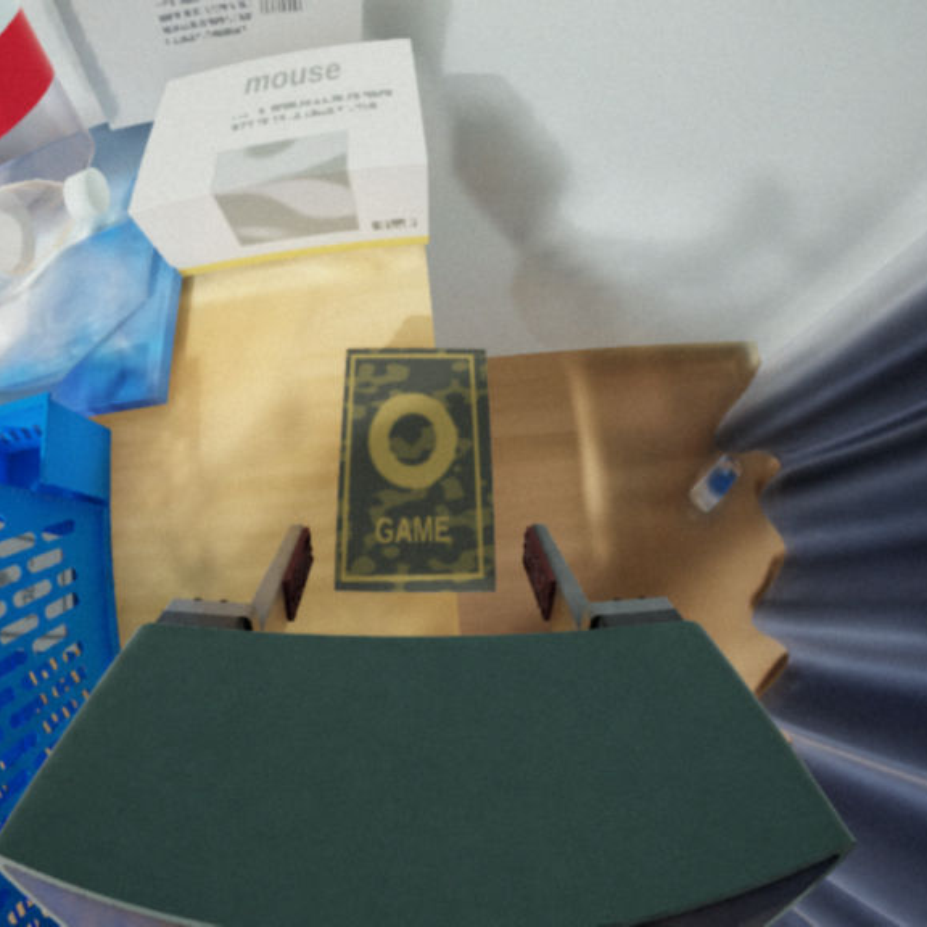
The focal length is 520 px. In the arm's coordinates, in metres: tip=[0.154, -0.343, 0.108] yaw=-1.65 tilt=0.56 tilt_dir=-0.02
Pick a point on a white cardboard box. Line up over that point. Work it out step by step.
White cardboard box: at (243, 190)
Going straight down, the gripper lands at: (419, 549)
Offset right in the image ≈ -0.078 m
Offset up in the image ≈ 0.155 m
Image right, in the arm's axes = (cos(yaw), sin(yaw)) = (cos(-1.65), sin(-1.65)) = (-0.079, -0.997)
Image up, in the arm's axes = (-sin(yaw), cos(yaw)) = (0.997, -0.079)
Move = offset right * image right + offset up * image up = -0.078 * (-0.079, -0.997) + 0.155 * (0.997, -0.079) = (0.161, 0.066) m
Goal = tip + move = (0.154, -0.343) + (0.161, 0.066) = (0.315, -0.277) m
Distance to move = sqrt(0.161^2 + 0.066^2) = 0.174 m
Lined up already (within 0.02 m)? 0.174 >= 0.02, so no
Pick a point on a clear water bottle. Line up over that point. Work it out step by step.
Clear water bottle: at (41, 222)
Going straight down, the gripper lands at: (419, 549)
Offset right in the image ≈ -0.213 m
Offset up in the image ≈ 0.171 m
Image right, in the arm's axes = (cos(yaw), sin(yaw)) = (cos(-1.65), sin(-1.65)) = (-0.079, -0.997)
Image up, in the arm's axes = (-sin(yaw), cos(yaw)) = (0.997, -0.079)
Move = offset right * image right + offset up * image up = -0.213 * (-0.079, -0.997) + 0.171 * (0.997, -0.079) = (0.187, 0.199) m
Goal = tip + move = (0.154, -0.343) + (0.187, 0.199) = (0.341, -0.144) m
Distance to move = sqrt(0.187^2 + 0.199^2) = 0.273 m
Lined up already (within 0.02 m)? 0.273 >= 0.02, so no
